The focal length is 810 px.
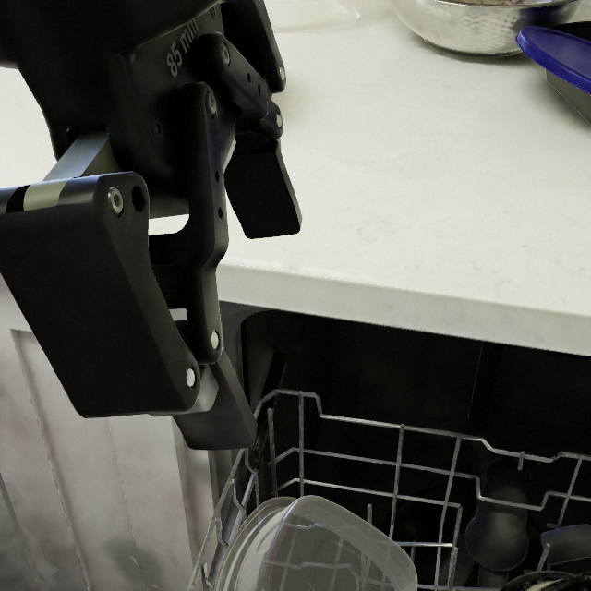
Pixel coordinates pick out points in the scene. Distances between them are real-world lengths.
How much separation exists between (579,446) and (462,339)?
0.985 ft

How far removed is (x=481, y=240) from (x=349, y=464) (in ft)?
2.865

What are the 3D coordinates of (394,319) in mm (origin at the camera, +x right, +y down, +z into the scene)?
(75, 18, 608)

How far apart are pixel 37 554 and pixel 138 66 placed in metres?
0.945

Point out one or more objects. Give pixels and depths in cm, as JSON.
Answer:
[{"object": "blue lid", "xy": [544, 52], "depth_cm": 73.4}]

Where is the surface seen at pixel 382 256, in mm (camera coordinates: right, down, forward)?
(67, -30, 619)

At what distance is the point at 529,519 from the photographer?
131.2 centimetres

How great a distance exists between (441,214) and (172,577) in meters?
0.564

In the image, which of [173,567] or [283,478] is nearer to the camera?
[173,567]

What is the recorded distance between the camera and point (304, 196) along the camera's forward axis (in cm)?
68.6

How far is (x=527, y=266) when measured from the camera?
609mm

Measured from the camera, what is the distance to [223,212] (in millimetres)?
201

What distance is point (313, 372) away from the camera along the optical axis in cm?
126.6

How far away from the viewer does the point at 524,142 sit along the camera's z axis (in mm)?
757

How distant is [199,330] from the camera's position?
0.196 meters

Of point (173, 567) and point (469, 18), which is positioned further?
point (173, 567)

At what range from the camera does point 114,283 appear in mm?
160

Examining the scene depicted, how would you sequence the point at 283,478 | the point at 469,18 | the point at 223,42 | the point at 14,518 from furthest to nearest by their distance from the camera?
the point at 283,478 → the point at 14,518 → the point at 469,18 → the point at 223,42
